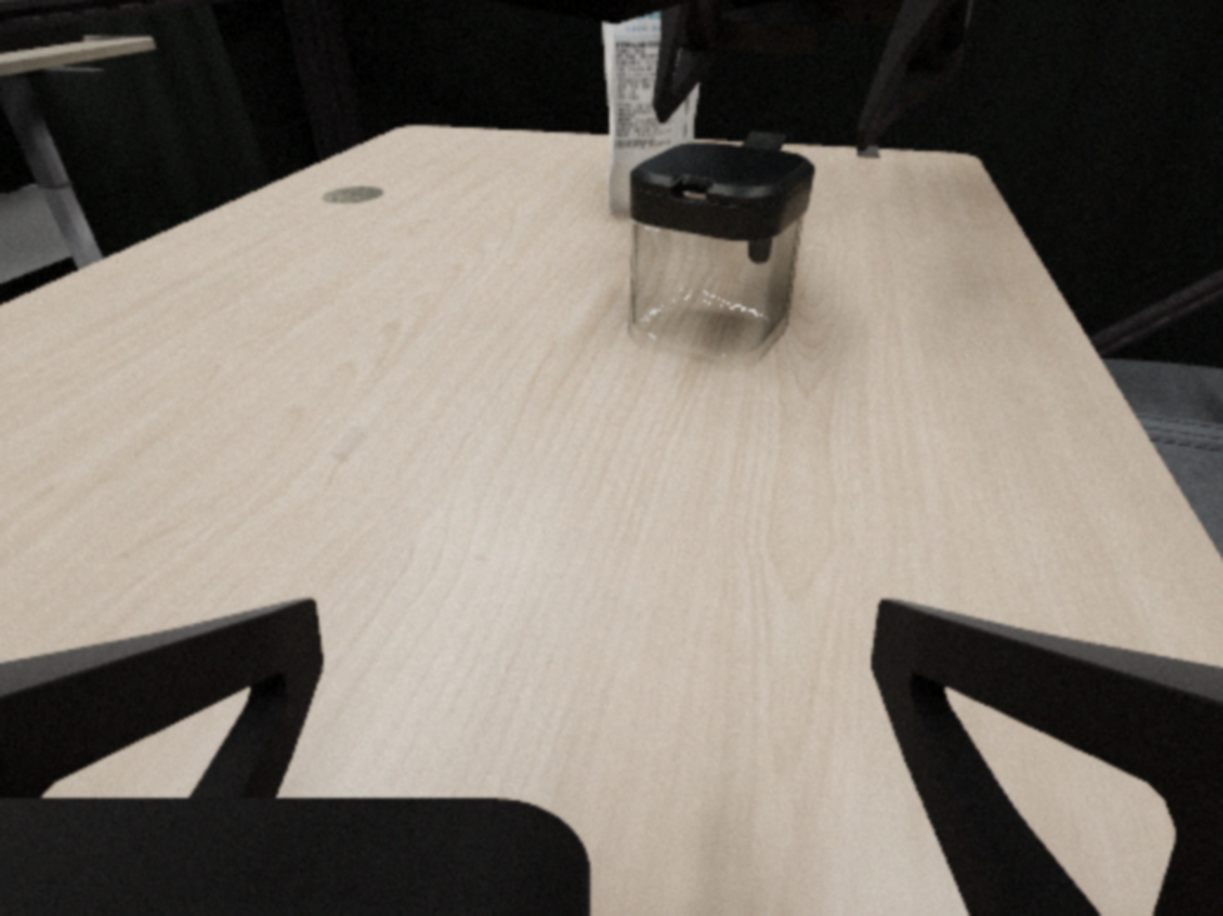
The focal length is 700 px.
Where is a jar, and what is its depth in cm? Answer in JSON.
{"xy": [681, 206], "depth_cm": 30.4}
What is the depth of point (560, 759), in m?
0.182
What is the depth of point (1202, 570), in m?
0.233
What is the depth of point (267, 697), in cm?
11.1
